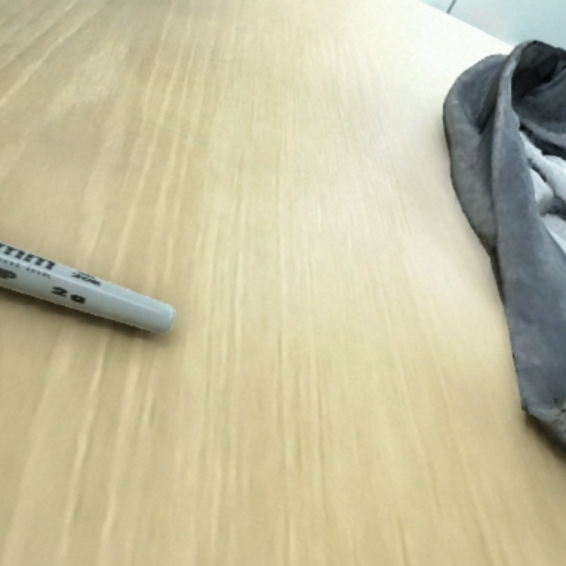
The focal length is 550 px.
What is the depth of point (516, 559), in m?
0.16
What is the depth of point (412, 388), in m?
0.19
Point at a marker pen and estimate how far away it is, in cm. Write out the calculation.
Location: (52, 285)
Endpoints: (12, 290), (25, 252)
Apparent size = √((25 - 12)² + (290 - 252)²) = 40 px
Physical size ≈ 1.1 cm
Distance = focal length × physical size / apparent size = 550 × 1.1 / 40 = 15.1 cm
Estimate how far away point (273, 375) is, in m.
0.17
